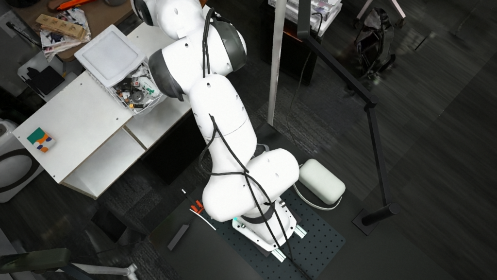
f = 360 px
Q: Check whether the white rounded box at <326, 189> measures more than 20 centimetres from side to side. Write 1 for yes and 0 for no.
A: 0
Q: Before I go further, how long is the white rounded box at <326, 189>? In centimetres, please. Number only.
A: 16
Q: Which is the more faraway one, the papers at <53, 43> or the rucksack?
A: rucksack
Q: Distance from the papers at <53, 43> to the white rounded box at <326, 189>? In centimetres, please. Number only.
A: 132
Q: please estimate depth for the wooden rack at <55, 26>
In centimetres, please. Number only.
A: 156
